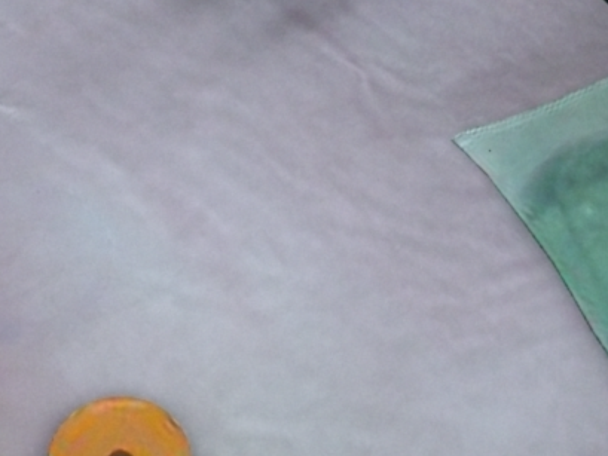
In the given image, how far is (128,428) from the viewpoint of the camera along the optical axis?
70.7cm

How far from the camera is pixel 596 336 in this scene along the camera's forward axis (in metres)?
0.816

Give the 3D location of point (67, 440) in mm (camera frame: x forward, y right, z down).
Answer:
(696, -147, 132)

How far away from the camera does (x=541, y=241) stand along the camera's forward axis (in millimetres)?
851

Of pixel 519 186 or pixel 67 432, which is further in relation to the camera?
pixel 519 186

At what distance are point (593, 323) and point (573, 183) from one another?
115mm

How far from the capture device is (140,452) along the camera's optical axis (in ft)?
2.298

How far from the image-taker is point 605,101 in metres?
0.936

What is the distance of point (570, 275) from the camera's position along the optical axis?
837mm

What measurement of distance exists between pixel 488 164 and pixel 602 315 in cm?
14.9

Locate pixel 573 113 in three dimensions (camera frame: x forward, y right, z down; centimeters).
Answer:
(92.3, 22.0, -9.4)

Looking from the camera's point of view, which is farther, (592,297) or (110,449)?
(592,297)

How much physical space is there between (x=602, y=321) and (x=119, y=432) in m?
0.357

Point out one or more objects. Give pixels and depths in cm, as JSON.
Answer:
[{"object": "orange round disc", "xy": [128, 419], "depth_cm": 71.0}]

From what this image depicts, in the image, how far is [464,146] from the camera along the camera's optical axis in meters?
0.887

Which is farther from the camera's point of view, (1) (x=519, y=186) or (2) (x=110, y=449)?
(1) (x=519, y=186)

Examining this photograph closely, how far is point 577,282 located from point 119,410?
350 mm

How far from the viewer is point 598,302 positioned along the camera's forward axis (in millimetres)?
824
